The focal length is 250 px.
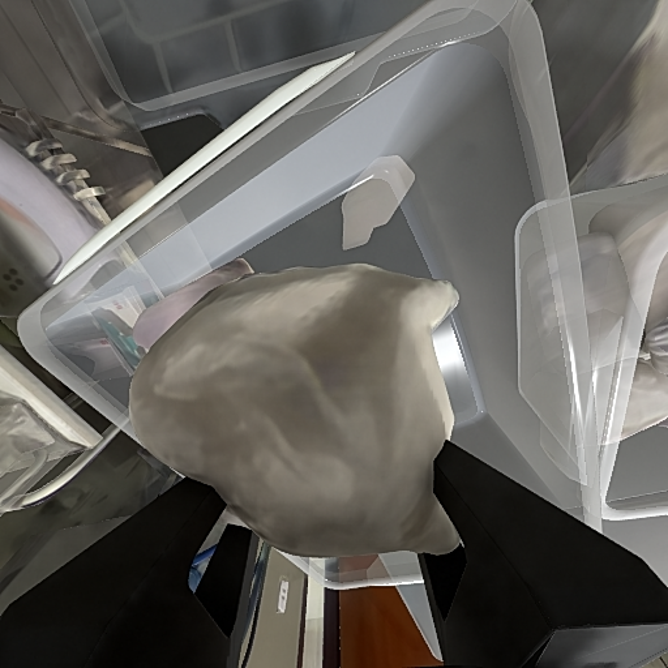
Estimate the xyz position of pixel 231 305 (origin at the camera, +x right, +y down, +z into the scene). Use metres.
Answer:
(-0.028, -0.008, 0.068)

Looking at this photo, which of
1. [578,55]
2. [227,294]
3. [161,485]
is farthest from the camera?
[161,485]

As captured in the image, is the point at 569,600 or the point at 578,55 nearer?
the point at 569,600

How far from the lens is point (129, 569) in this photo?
0.138 ft

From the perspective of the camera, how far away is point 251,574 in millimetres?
81

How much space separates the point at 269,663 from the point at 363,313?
180.6cm

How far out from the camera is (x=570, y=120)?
16.0 cm

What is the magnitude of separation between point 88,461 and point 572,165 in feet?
2.153

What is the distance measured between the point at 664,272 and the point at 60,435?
709mm

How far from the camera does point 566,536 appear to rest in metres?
0.040

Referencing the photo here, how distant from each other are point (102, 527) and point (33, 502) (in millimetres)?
165

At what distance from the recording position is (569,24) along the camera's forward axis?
0.140 m

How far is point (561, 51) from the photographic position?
14.8 cm

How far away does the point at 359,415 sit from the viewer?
0.159ft

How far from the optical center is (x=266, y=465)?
0.051 meters

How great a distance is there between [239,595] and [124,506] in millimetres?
1003

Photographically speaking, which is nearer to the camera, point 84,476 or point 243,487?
point 243,487

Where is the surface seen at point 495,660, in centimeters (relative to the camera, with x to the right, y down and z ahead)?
(2.8, 5.6, 4.3)

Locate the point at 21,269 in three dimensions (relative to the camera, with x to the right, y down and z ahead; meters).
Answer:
(-0.595, -0.123, 0.473)

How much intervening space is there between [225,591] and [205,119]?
284mm

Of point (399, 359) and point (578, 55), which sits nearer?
point (399, 359)

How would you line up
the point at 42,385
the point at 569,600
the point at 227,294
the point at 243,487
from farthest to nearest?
the point at 42,385, the point at 227,294, the point at 243,487, the point at 569,600

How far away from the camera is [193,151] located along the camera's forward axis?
0.207 meters
